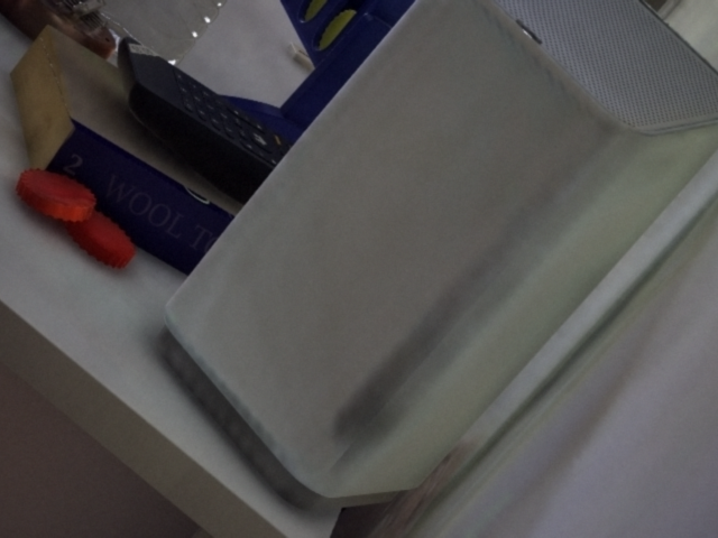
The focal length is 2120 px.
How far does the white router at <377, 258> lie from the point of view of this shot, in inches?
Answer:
30.7 in
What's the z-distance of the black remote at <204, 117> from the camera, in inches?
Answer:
36.0 in
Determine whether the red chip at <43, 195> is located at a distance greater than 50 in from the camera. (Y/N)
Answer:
N
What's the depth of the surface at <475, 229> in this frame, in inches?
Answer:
30.1 in
